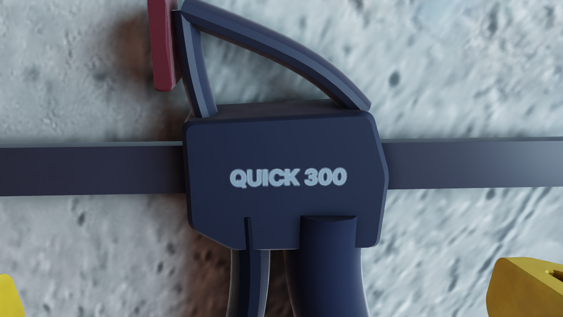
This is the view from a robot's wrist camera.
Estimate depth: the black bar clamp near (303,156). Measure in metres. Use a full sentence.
From the viewpoint of this photo, the black bar clamp near (303,156) is 0.168 metres away.
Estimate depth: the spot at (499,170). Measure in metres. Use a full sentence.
From the viewpoint of this photo, the spot at (499,170) is 0.184 metres away.
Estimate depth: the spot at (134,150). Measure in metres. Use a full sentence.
From the viewpoint of this photo, the spot at (134,150) is 0.175 metres away.
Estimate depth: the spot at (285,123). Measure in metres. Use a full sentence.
From the viewpoint of this photo, the spot at (285,123) is 0.164 metres away.
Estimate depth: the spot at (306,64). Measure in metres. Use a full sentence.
From the viewpoint of this photo, the spot at (306,64) is 0.161 metres away.
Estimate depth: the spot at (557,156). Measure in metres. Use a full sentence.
From the viewpoint of this photo, the spot at (557,156) is 0.184 metres away.
